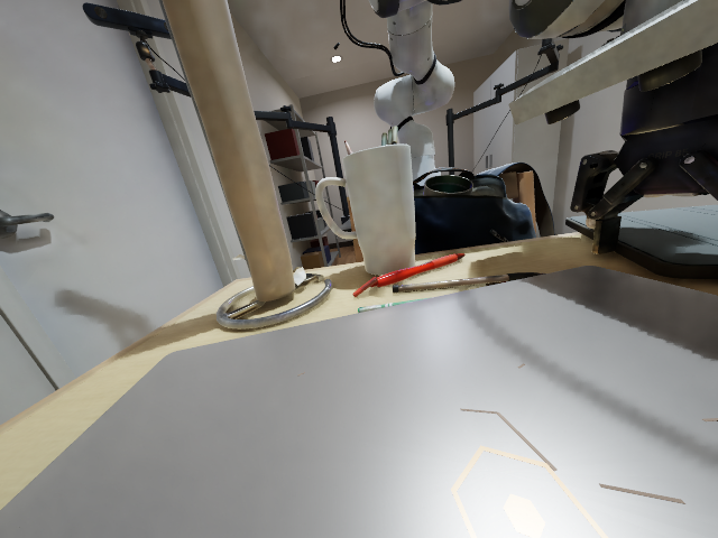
**how far the white mug at (x=386, y=213) from the brown tube at (x=267, y=257)
(in cm) Use a full sentence.**
The estimated distance from the brown tube at (x=267, y=257) to the white mug at (x=386, y=213) is 14.2 cm.

**what depth is the silver holder at (x=229, y=321) at
(in cm) Use a full sentence.**
The depth of the silver holder at (x=229, y=321) is 22.0 cm.

**distance from camera to the white mug at (x=386, y=213)? (in cm) Use a full sentence.**
The white mug at (x=386, y=213) sits 26.4 cm from the camera.

**Checking: how far is the red pen at (x=399, y=275) from my camera right now? (in cm) Use a full sentence.**
The red pen at (x=399, y=275) appears at a camera distance of 26.3 cm.

**What is the distance between the camera and point (x=664, y=164)? (in cm) Use a full sentence.**
The range from the camera to point (x=664, y=164) is 17.9 cm.

**Please tell me whether the brown tube at (x=267, y=257) or point (x=303, y=445) is farther from the camera. Use a full sentence.**
Of the brown tube at (x=267, y=257) and point (x=303, y=445), the one with the larger depth is the brown tube at (x=267, y=257).

**Measure the straight-line distance from point (x=303, y=445) to the silver holder at (x=229, y=321). (in cm) Use a full sentence.**
Taking depth into account, point (x=303, y=445) and the silver holder at (x=229, y=321) are 17.3 cm apart.

**What is the depth value of point (x=138, y=531)? (in cm) Use a full sentence.**
Measured from the camera, point (x=138, y=531) is 6.8 cm away.

